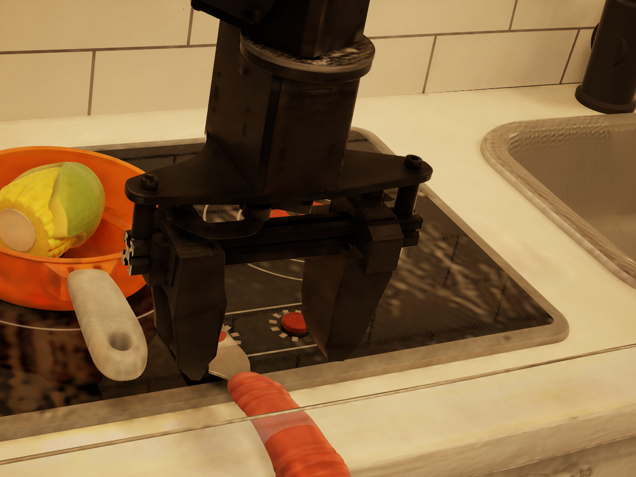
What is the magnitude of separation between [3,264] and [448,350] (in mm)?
178

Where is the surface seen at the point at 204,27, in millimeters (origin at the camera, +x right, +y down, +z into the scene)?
(-58, -107, 672)

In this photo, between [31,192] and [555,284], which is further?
[555,284]

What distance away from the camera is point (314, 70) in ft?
1.193

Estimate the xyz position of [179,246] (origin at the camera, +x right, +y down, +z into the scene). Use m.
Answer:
(-0.041, 0.002, 0.386)

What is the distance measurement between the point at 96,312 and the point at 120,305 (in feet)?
0.035

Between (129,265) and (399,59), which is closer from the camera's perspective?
(129,265)

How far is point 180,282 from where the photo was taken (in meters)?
0.388

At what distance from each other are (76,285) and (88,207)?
58 mm

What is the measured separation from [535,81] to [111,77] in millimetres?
270

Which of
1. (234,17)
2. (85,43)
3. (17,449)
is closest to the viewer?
(234,17)

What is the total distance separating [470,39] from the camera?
756 mm

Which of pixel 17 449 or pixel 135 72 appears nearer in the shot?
pixel 17 449

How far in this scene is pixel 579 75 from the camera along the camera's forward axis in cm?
80.9

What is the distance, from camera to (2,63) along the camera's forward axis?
632mm

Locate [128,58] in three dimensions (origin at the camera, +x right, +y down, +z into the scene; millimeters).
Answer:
(-95, -90, 662)

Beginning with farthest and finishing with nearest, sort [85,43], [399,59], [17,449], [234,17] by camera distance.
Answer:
[399,59]
[85,43]
[17,449]
[234,17]

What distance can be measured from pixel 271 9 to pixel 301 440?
147 mm

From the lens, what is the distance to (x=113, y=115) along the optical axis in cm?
67.2

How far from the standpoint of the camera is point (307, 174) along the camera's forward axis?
0.391m

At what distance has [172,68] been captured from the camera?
0.676 m

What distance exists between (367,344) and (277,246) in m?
0.126

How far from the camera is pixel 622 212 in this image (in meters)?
0.790
